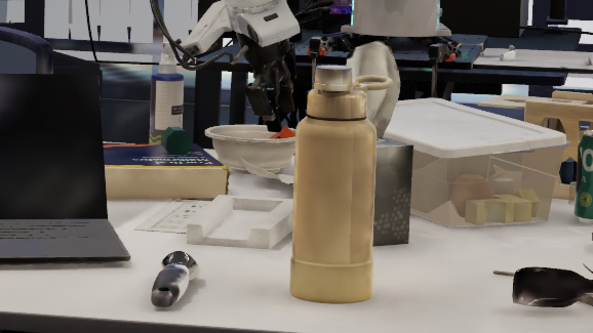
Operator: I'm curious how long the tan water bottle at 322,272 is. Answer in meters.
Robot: ~0.21 m
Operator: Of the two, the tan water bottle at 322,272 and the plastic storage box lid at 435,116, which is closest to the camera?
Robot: the tan water bottle
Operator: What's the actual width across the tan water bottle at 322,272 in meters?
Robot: ~0.09 m
